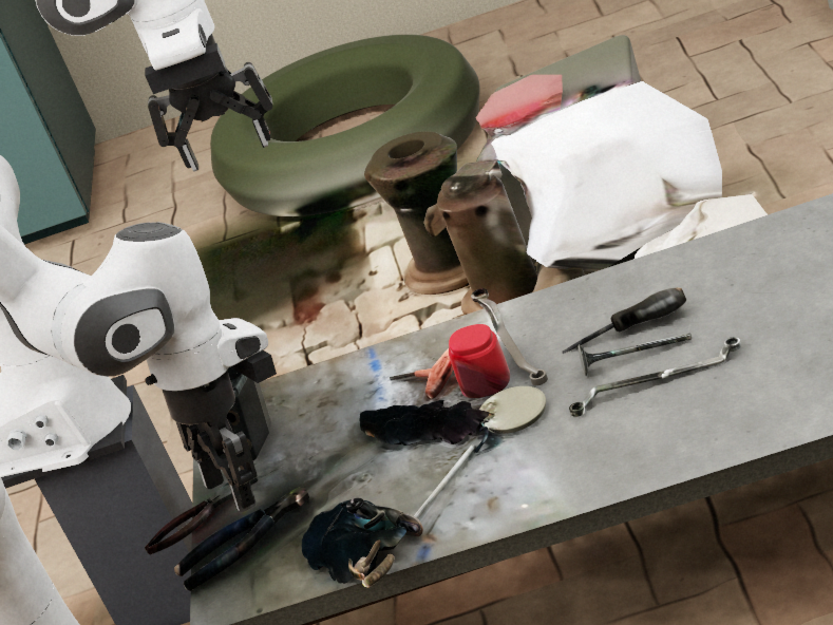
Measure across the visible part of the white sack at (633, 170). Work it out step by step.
Real size ≈ 32.8 cm
Endpoints: (528, 206), (714, 144)
Size in the image = √((714 − 528)² + (206 − 144)²) = 196 px
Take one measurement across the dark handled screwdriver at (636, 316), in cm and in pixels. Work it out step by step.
Real size ≈ 16.8 cm
Endpoints: (562, 353), (684, 293)
Size in the image = √((684 − 562)² + (353 − 293)²) = 136 px
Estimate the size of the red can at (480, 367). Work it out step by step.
Real size ≈ 9.1 cm
Endpoints: (466, 326), (490, 395)
Size in the image = √((490 − 466)² + (395 − 326)²) = 73 px
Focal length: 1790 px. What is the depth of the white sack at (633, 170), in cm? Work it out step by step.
Distance from the camera = focal length × real size / size in the image = 1790 × 32.8 / 196 = 299.6 cm
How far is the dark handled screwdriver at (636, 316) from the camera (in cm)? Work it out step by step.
Distance from the camera = focal length × real size / size in the image = 1790 × 16.8 / 136 = 221.1 cm
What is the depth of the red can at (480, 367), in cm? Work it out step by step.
Distance from the camera = focal length × real size / size in the image = 1790 × 9.1 / 73 = 223.1 cm
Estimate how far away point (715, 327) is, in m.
2.192
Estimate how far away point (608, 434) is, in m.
2.075
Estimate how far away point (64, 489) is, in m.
2.383
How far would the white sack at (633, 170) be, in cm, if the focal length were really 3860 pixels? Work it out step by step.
Distance from the camera = focal length × real size / size in the image = 3860 × 32.8 / 196 = 646.0 cm
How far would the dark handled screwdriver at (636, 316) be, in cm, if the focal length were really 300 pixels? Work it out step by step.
Distance from the camera = focal length × real size / size in the image = 300 × 16.8 / 136 = 37.1 cm
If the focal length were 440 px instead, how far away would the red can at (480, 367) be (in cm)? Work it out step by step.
Distance from the camera = focal length × real size / size in the image = 440 × 9.1 / 73 = 54.8 cm
